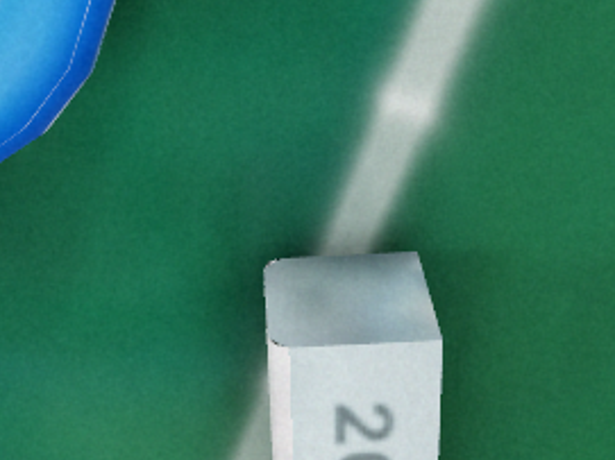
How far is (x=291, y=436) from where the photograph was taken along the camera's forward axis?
18.9cm

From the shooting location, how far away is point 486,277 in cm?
21.3

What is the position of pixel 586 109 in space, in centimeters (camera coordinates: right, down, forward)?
(4.5, -2.0, 19.4)

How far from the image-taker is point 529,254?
211 millimetres

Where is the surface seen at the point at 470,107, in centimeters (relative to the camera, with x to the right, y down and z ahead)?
(2.6, -2.0, 19.1)

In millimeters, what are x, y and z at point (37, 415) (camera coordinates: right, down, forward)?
(-50, 34, 219)

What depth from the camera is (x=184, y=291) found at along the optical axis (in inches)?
8.09

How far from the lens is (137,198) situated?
0.193m

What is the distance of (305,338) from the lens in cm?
18.2

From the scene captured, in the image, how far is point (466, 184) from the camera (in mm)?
200

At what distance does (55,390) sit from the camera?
0.707ft

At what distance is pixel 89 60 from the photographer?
12.2 cm
